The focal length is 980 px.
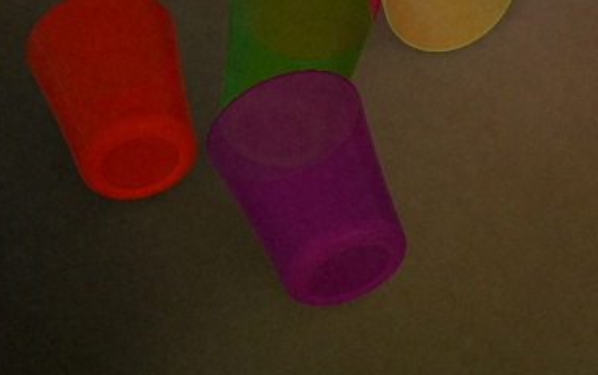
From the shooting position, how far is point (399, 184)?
46.7 cm

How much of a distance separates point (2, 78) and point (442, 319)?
0.927 feet

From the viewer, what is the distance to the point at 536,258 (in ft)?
1.41

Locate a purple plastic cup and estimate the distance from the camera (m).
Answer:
(325,173), 0.393 m

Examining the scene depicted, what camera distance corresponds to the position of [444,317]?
1.356ft

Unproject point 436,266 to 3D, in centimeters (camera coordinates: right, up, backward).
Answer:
(6.1, -3.5, -43.2)

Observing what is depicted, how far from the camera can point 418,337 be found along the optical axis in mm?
408

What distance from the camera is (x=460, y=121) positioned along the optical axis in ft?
1.62

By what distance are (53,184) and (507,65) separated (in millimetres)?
242

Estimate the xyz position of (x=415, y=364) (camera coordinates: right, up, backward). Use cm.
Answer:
(4.7, -7.2, -39.9)

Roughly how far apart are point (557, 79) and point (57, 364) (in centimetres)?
28.6

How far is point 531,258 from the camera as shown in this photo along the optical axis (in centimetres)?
43.1

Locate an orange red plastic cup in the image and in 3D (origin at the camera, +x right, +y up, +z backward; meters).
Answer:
(116, 36), at (-0.084, 0.070, -0.455)

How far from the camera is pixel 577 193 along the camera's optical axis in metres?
0.46

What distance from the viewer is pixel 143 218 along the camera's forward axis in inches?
18.30

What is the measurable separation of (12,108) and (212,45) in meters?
0.11
